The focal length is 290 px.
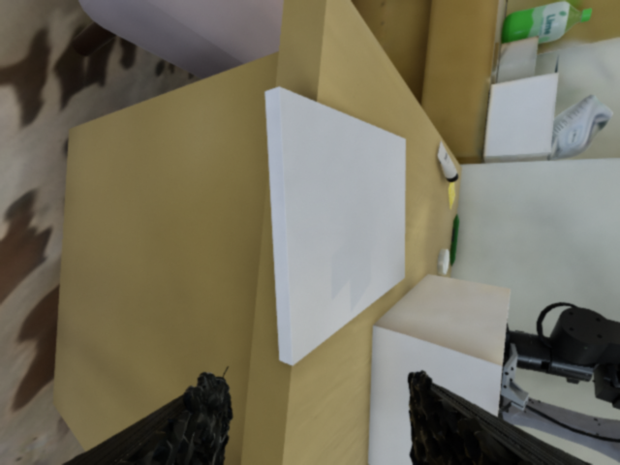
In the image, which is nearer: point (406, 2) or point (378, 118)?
point (378, 118)

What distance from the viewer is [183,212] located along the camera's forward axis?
39.8cm

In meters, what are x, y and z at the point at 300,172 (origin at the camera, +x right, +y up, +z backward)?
(-0.007, 0.046, -0.224)

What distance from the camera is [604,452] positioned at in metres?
0.542

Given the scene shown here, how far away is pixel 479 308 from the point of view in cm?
44.1

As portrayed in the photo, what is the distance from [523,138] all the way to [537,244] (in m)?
0.286

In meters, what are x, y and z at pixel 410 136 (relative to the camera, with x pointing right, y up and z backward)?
(0.156, 0.150, -0.449)

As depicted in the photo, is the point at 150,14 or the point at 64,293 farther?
the point at 64,293

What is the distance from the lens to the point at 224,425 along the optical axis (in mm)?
67

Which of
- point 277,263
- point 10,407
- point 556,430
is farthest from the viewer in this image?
point 10,407

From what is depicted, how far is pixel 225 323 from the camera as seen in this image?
34.1 centimetres

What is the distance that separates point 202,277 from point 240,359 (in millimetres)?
113

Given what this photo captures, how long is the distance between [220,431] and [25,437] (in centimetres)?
100.0

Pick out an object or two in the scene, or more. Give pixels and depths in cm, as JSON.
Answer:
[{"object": "white tube", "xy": [449, 169], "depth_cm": 62.3}, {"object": "white board", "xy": [324, 190], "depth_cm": 25.1}, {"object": "white carton", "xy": [529, 131], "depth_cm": 76.5}]

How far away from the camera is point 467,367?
12.82 inches

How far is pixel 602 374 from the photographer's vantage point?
415mm

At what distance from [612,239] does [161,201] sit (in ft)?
3.138

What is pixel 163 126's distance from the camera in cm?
43.6
